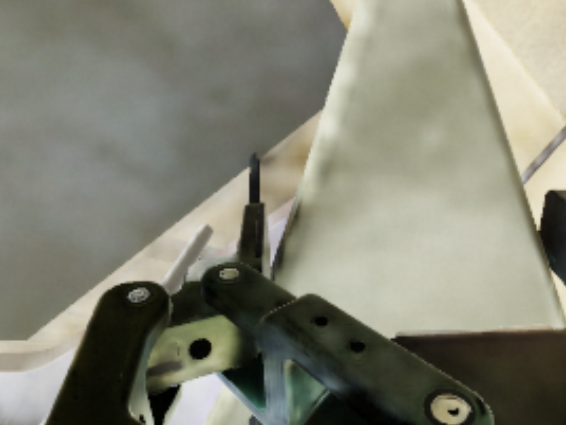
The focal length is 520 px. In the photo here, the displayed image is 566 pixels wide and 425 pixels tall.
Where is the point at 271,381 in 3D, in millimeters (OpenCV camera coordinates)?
(-2, 32, 99)

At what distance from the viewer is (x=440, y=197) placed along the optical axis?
0.14 metres

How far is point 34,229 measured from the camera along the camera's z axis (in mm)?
220

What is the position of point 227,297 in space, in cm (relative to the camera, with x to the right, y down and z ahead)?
(-1.1, 1.7, 10.6)

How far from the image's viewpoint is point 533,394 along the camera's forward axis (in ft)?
0.27

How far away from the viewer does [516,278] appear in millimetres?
151

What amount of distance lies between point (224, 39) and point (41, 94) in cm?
7.1

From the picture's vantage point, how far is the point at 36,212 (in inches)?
8.52

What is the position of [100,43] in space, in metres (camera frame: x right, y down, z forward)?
(-0.064, -0.060, 0.188)

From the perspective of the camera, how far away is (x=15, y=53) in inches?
7.47

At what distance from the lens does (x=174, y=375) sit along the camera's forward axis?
11.3cm

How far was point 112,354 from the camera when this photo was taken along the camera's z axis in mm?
92

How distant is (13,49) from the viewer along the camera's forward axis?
18.9 cm
